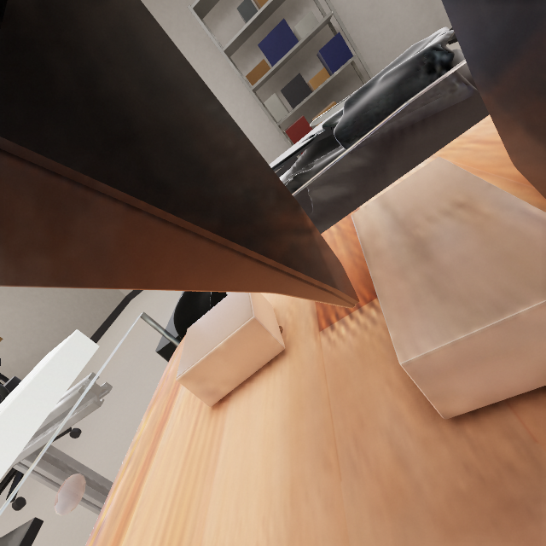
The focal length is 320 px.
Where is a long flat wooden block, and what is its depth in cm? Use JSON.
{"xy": [436, 239], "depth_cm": 5.9}
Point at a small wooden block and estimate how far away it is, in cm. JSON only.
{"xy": [208, 363], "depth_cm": 9.0}
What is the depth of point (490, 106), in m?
0.061
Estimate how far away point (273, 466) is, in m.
0.064
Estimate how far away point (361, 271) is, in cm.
9.7
